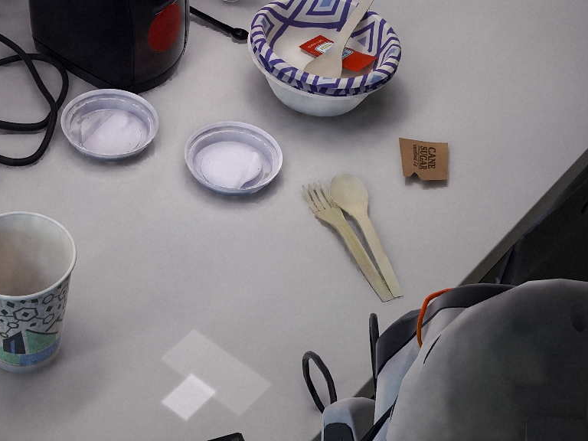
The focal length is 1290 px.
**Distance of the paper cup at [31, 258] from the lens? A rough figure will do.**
The camera is 41 inches from the paper cup at [31, 258].

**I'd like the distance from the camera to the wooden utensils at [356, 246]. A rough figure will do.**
It's 46 inches away.

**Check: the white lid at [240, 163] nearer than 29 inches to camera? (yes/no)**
no

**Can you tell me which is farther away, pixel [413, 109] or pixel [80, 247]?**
Probably pixel [413, 109].

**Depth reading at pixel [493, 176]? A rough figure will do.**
Close to 50 inches.

